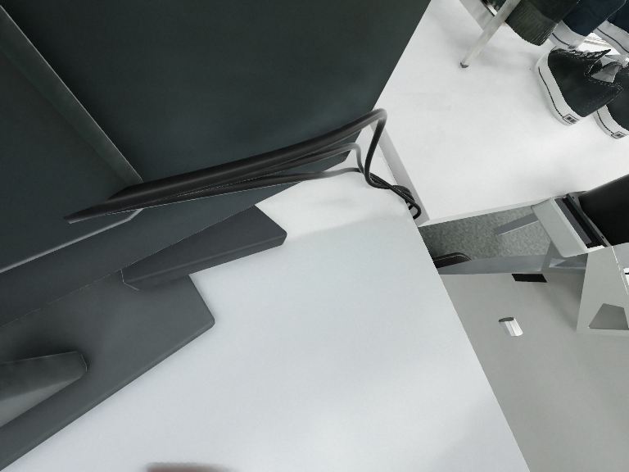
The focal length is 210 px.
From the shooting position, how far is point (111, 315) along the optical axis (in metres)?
0.155

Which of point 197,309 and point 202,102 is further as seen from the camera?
point 197,309

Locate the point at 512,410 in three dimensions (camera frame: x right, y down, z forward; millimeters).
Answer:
(586, 515, 629)

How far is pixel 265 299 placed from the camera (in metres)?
0.193

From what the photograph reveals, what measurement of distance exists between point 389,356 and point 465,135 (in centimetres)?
37.5

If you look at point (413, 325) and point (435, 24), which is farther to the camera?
point (435, 24)

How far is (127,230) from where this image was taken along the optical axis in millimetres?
105

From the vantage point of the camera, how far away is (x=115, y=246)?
0.357 feet

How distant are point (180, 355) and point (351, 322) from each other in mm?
145

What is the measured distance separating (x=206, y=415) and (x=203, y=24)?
0.713ft

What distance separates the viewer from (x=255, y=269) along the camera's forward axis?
20.1 cm

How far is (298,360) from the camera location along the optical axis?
7.14 inches

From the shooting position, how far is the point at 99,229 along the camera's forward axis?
0.067m

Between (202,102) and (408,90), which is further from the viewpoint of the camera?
(408,90)

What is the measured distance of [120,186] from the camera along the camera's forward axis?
0.061 meters

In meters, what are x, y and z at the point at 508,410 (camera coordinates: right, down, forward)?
(0.582, 0.523, 0.638)

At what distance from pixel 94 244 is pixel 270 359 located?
14.2 centimetres
